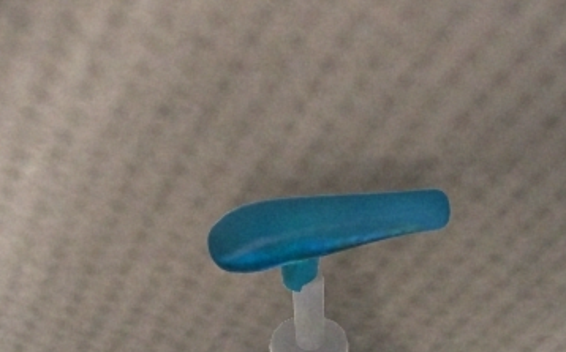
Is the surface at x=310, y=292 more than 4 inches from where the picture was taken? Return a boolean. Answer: true
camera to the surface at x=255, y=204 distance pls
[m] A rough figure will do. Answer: Close to 0.17 metres.
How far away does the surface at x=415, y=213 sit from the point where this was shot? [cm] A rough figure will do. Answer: 16 centimetres or so.
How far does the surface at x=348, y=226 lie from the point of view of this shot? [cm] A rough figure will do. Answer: Roughly 16 centimetres from the viewpoint.
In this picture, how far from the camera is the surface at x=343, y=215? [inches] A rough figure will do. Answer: Somewhere near 6 inches.
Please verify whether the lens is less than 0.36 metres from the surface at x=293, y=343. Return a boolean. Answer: true
